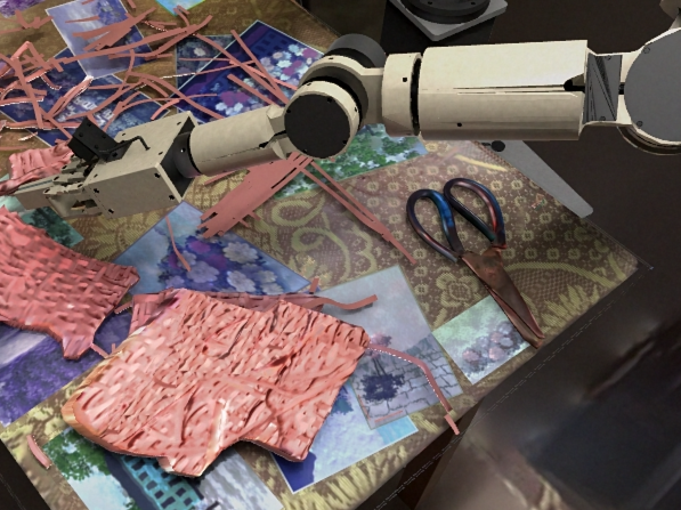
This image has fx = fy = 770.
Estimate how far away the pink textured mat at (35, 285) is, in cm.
80.2
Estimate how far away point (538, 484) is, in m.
1.481
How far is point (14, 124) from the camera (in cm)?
90.2
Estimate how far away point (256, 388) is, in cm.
69.3
